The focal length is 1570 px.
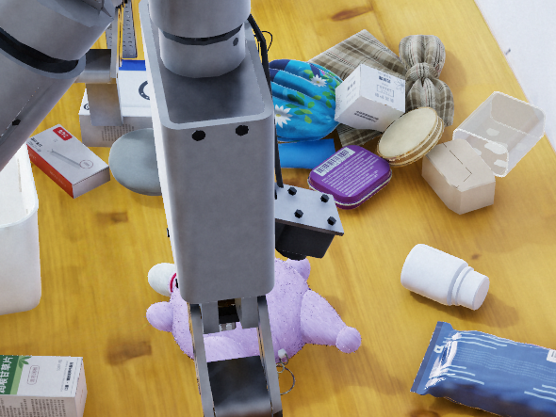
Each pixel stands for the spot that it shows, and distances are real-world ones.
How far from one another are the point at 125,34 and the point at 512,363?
0.427m

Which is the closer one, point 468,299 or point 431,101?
point 468,299

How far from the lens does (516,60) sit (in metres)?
1.273

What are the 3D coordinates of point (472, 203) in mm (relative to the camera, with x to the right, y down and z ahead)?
(141, -3, 1139)

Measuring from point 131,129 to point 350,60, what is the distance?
0.662ft

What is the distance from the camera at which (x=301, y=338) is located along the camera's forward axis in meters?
1.007

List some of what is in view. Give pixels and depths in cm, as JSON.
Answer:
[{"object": "beige block", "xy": [458, 176], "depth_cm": 113.8}, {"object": "small white carton", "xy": [353, 105], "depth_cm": 117.7}, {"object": "dark blue packet", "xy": [472, 360], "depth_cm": 99.4}, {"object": "round cream disc", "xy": [417, 133], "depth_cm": 115.2}]

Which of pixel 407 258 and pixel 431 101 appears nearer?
pixel 407 258

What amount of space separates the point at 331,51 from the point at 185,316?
363 mm

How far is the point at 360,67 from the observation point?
118.1cm

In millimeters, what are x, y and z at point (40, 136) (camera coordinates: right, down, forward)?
(-182, -56, 1196)

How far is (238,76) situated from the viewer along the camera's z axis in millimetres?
618

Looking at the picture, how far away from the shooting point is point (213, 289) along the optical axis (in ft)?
2.128

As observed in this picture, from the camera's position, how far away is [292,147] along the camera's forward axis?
1185 mm

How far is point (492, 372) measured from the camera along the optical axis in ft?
3.239

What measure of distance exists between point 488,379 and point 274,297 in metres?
0.145

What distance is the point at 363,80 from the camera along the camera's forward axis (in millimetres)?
1174

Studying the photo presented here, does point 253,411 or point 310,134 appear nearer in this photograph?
point 253,411
